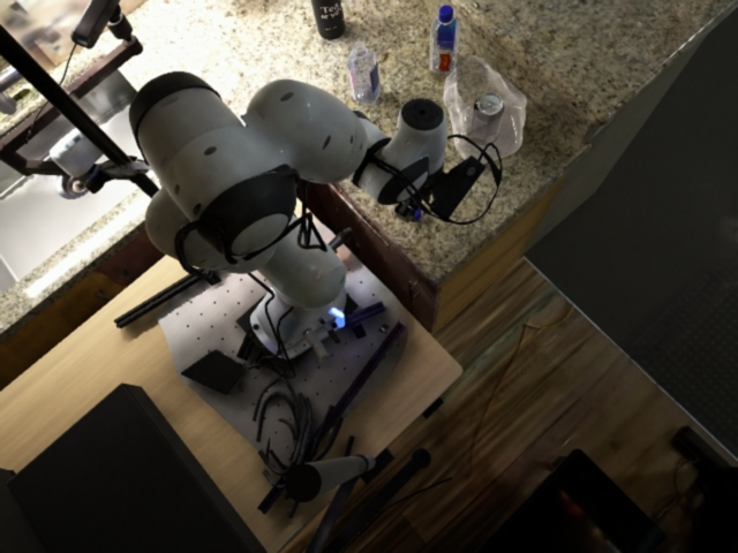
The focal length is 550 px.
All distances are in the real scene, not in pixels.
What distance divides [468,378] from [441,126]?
4.394 ft

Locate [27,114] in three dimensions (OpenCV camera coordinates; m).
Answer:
(-0.885, -0.419, 1.425)

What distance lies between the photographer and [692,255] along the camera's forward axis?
209.1 cm

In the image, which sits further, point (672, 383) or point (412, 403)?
point (672, 383)

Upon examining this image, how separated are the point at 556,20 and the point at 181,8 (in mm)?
965

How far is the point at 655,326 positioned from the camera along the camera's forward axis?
202.9 centimetres

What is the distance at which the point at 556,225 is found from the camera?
215.5 cm

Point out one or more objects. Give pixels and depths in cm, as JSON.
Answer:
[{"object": "dark grey bottle", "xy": [322, 9], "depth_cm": 130.1}, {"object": "blue capped water bottle", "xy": [444, 31], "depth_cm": 121.2}, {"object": "clear water bottle", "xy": [367, 83], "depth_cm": 125.3}]

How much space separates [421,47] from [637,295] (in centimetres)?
128.9

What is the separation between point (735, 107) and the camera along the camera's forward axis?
88.32 inches

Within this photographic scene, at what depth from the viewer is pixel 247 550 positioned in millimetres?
1049

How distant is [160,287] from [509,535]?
1.08m

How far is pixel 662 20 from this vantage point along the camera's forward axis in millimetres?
1201

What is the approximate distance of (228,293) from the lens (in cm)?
128.2

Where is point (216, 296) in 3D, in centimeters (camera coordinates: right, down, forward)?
(-35.6, 4.7, 128.2)

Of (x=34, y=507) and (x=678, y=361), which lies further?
(x=678, y=361)

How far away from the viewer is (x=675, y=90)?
2.29 metres

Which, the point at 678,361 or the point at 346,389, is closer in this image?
the point at 346,389
